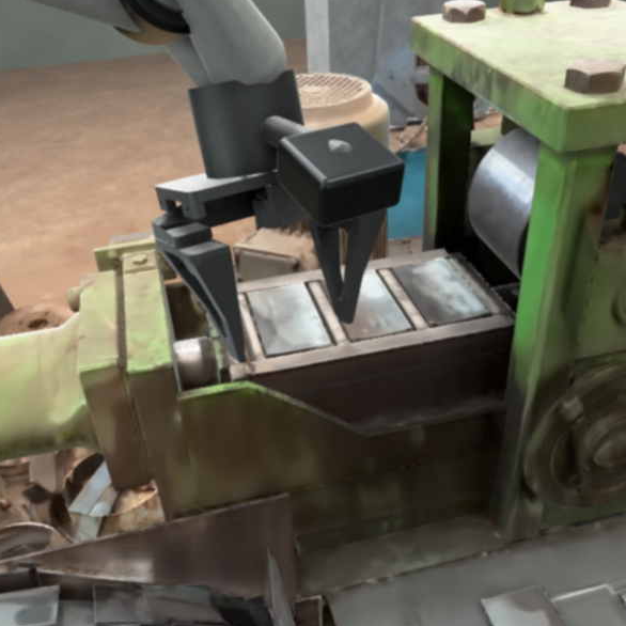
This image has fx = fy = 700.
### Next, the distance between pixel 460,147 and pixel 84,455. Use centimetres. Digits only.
145

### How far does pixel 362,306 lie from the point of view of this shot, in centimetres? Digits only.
70

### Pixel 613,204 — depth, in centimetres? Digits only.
63

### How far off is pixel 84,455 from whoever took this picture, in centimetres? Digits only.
185

